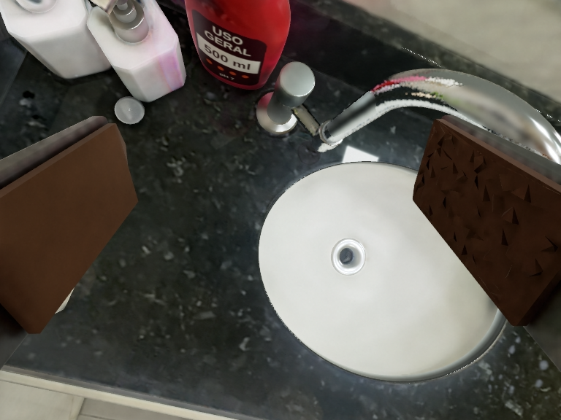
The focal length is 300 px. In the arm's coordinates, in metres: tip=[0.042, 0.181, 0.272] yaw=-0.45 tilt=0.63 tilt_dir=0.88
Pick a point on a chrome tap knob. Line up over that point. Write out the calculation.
Chrome tap knob: at (299, 87)
Spot straight below the gripper: (236, 208)
Error right in the image ≈ 0.048 m
Error up in the image ≈ 0.098 m
Image right, in the arm's axes = (cos(yaw), sin(yaw)) = (cos(-0.45), sin(-0.45)) = (0.900, -0.435)
Image up, in the arm's axes = (-sin(yaw), cos(yaw)) = (0.435, 0.900)
Move = error right * image right + error up * image up = 0.048 * (0.900, -0.435) + 0.098 * (0.435, 0.900) = (0.086, 0.067) m
New position = tip + move = (0.042, 0.181) + (0.086, 0.067) = (0.128, 0.248) m
Distance to move = sqrt(0.086^2 + 0.067^2) = 0.109 m
Lined up to begin with (within 0.02 m)? 0.109 >= 0.02, so no
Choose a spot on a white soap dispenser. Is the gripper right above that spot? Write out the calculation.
White soap dispenser: at (163, 74)
Spot straight below the gripper: (236, 208)
Error right in the image ≈ -0.067 m
Error up in the image ≈ 0.121 m
Image right, in the arm's axes = (cos(yaw), sin(yaw)) = (cos(-0.45), sin(-0.45)) = (0.900, -0.435)
Image up, in the arm's axes = (-sin(yaw), cos(yaw)) = (0.435, 0.900)
Move = error right * image right + error up * image up = -0.067 * (0.900, -0.435) + 0.121 * (0.435, 0.900) = (-0.008, 0.138) m
New position = tip + move = (0.042, 0.181) + (-0.008, 0.138) = (0.034, 0.319) m
Distance to move = sqrt((-0.008)^2 + 0.138^2) = 0.138 m
Lined up (within 0.02 m)? 0.138 >= 0.02, so no
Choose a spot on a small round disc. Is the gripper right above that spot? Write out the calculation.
Small round disc: at (133, 106)
Spot straight below the gripper: (236, 208)
Error right in the image ≈ -0.101 m
Error up in the image ≈ 0.102 m
Image right, in the arm's axes = (cos(yaw), sin(yaw)) = (cos(-0.45), sin(-0.45)) = (0.900, -0.435)
Image up, in the arm's axes = (-sin(yaw), cos(yaw)) = (0.435, 0.900)
Move = error right * image right + error up * image up = -0.101 * (0.900, -0.435) + 0.102 * (0.435, 0.900) = (-0.047, 0.136) m
New position = tip + move = (0.042, 0.181) + (-0.047, 0.136) = (-0.005, 0.317) m
Distance to move = sqrt((-0.047)^2 + 0.136^2) = 0.144 m
Lined up (within 0.02 m)? 0.144 >= 0.02, so no
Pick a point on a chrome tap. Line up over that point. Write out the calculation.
Chrome tap: at (269, 117)
Spot straight below the gripper: (236, 208)
Error right in the image ≈ 0.036 m
Error up in the image ≈ 0.098 m
Image right, in the arm's axes = (cos(yaw), sin(yaw)) = (cos(-0.45), sin(-0.45)) = (0.900, -0.435)
Image up, in the arm's axes = (-sin(yaw), cos(yaw)) = (0.435, 0.900)
Move = error right * image right + error up * image up = 0.036 * (0.900, -0.435) + 0.098 * (0.435, 0.900) = (0.075, 0.073) m
New position = tip + move = (0.042, 0.181) + (0.075, 0.073) = (0.117, 0.254) m
Distance to move = sqrt(0.075^2 + 0.073^2) = 0.105 m
Lined up to begin with (within 0.02 m)? 0.105 >= 0.02, so no
